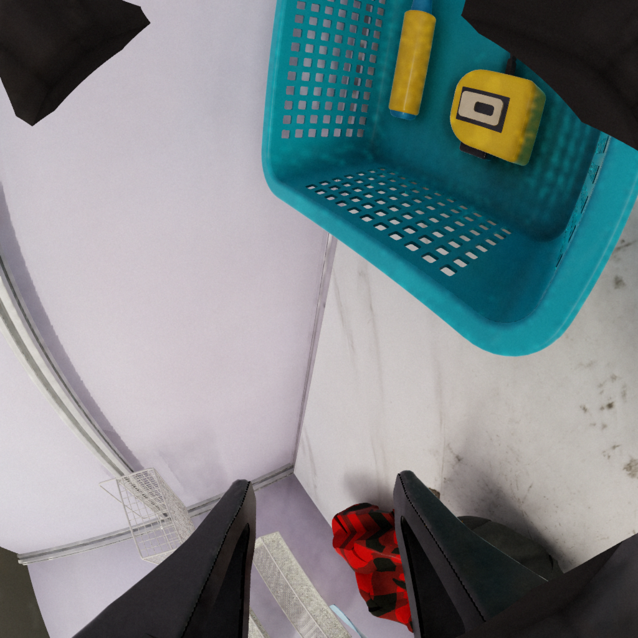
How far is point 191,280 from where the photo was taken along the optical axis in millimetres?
341

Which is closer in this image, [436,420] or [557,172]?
[557,172]

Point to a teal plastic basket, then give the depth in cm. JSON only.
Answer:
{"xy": [566, 255], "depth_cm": 8.6}

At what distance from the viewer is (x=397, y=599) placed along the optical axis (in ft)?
1.097

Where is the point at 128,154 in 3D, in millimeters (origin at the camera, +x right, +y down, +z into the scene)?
(-168, -145, 217)

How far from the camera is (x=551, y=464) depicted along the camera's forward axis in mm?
194

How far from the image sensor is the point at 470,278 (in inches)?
5.72

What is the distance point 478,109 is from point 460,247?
9.2 centimetres

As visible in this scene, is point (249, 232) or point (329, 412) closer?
point (249, 232)

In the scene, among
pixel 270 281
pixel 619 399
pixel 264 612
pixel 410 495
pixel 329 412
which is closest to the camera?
pixel 410 495

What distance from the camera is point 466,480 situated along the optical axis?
28.4 centimetres

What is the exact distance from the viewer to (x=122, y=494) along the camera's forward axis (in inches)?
20.49

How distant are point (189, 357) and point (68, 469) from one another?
1.106 ft

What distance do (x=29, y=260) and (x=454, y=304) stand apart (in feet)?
1.151

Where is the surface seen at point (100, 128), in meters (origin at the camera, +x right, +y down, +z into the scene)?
(-0.184, -0.161, 0.187)

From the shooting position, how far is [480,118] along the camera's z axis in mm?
149

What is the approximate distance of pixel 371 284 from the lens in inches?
13.27

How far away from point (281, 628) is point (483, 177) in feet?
3.207

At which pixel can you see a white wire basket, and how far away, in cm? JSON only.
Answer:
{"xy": [176, 506], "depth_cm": 50.5}
